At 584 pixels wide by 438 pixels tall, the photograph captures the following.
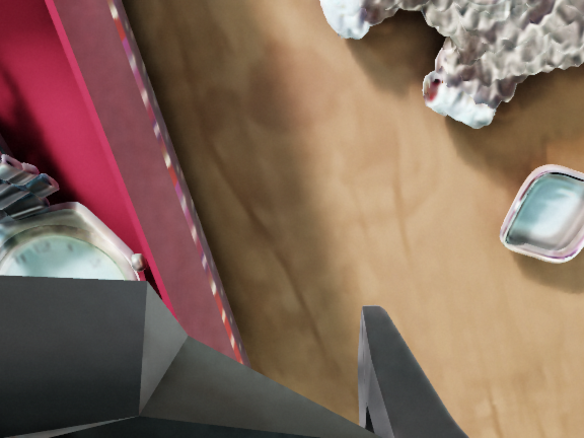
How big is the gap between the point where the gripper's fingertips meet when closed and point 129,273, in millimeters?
51

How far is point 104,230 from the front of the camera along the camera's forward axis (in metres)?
0.185

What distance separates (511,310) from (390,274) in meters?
0.028

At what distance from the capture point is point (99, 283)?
0.022 meters

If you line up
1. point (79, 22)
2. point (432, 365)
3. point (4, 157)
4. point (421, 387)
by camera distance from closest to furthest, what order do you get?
point (421, 387)
point (79, 22)
point (4, 157)
point (432, 365)

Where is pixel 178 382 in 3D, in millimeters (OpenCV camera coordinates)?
(-3, 4, 21)

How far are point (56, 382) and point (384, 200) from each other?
0.171 m

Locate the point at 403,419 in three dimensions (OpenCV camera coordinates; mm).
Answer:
(13, 23, 108)

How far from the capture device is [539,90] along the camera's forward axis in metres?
0.177

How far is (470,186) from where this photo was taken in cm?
18.7

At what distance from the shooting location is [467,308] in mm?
201

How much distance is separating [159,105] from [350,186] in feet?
0.136

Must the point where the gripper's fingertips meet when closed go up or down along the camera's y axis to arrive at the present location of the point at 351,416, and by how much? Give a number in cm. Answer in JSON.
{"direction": "down", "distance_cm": 2.9}

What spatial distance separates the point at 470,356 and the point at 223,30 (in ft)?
0.299

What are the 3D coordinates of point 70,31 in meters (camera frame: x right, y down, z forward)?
(-0.034, -0.029, 0.141)

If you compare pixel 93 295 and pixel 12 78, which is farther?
pixel 12 78

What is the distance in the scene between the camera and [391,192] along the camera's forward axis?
18.9 centimetres

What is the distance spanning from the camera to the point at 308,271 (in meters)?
0.199

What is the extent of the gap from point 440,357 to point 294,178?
0.180 ft

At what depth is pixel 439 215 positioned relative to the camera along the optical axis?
19.1 centimetres

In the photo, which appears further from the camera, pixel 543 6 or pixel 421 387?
pixel 543 6

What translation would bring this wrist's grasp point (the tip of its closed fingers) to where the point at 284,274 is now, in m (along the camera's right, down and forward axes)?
(0.005, -0.006, 0.056)

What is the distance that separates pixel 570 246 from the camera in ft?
0.625

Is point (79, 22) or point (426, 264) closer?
point (79, 22)

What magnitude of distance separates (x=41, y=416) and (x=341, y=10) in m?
0.152

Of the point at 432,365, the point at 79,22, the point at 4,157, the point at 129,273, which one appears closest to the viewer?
the point at 79,22

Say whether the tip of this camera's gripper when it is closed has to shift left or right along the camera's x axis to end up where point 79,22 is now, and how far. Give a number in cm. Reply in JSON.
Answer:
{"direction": "left", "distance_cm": 2.7}
